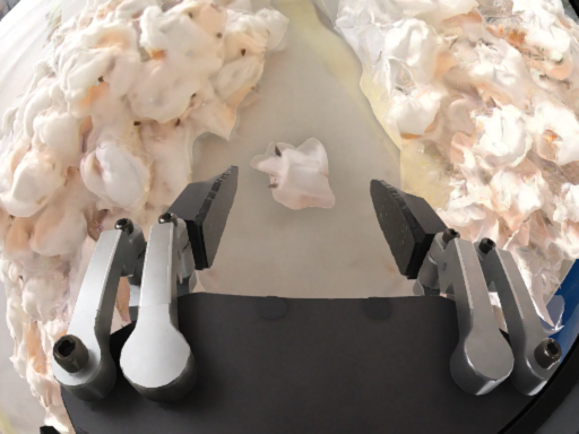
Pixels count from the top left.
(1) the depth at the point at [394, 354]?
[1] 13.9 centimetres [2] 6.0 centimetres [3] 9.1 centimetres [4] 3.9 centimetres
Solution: [4]
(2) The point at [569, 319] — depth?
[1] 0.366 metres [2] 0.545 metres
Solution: [1]
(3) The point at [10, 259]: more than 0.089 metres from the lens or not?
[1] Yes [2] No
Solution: [1]
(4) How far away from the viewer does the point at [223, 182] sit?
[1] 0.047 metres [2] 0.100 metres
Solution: [2]
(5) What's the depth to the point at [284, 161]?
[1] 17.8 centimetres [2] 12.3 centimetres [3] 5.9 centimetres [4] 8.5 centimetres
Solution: [1]
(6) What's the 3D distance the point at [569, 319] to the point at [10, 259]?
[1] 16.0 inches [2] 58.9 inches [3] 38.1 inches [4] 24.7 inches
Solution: [3]
